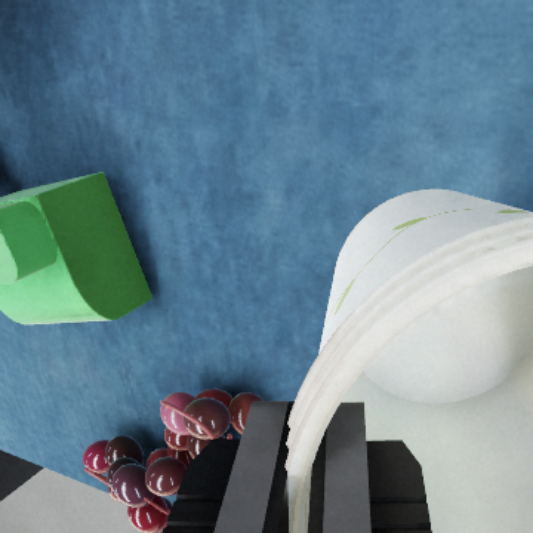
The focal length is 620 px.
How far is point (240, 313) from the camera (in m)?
0.276
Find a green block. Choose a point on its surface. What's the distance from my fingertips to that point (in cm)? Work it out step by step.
Where the fingertips would meet: at (308, 486), depth ≈ 8.6 cm
Green block: at (59, 240), depth ≈ 25.7 cm
Ahead = object depth - fingertip depth = 25.7 - 8.6 = 17.1 cm
Right of the fingertips ≈ -11.5 cm
Down from the fingertips ≈ -4.1 cm
Total distance = √(ahead² + right² + down²) = √(17.1² + (-11.5)² + (-4.1)²) = 21.0 cm
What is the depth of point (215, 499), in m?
0.075
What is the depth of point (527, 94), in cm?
18.8
